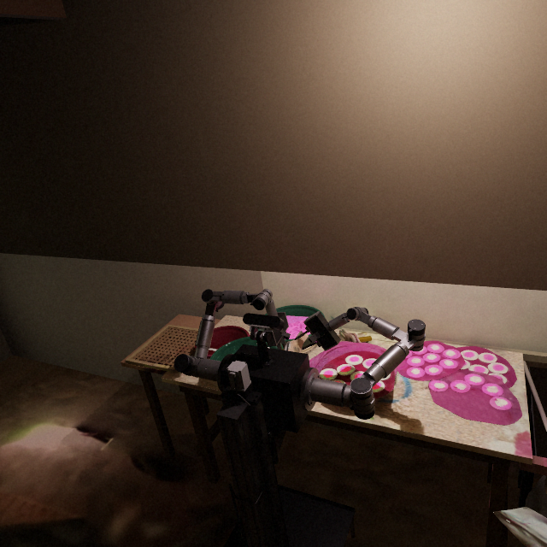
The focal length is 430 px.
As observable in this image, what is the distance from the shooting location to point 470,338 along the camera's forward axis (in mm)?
2208

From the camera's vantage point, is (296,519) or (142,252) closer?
(296,519)

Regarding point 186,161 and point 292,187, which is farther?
point 186,161

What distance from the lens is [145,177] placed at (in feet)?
8.815

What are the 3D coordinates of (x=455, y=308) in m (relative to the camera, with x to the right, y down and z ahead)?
(0.914, 0.179, 2.178)

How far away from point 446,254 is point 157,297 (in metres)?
1.974

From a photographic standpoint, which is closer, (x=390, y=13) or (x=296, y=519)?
(x=390, y=13)

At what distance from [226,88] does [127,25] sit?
65.6 centimetres

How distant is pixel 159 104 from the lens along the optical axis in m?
2.422

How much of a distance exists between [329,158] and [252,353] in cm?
104.4

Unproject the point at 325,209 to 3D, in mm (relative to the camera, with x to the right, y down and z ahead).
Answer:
(270, -332, 2256)

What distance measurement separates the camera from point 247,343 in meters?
2.287

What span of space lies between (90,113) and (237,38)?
1.128m

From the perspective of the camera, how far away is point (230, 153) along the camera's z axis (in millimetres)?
2358

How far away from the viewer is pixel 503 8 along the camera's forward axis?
5.260ft

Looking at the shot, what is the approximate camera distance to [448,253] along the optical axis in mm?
2075

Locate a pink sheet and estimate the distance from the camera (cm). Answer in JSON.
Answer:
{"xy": [340, 350], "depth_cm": 218.3}

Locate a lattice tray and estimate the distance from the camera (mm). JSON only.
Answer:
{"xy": [155, 366], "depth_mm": 2387}

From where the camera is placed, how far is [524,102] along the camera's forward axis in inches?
66.80
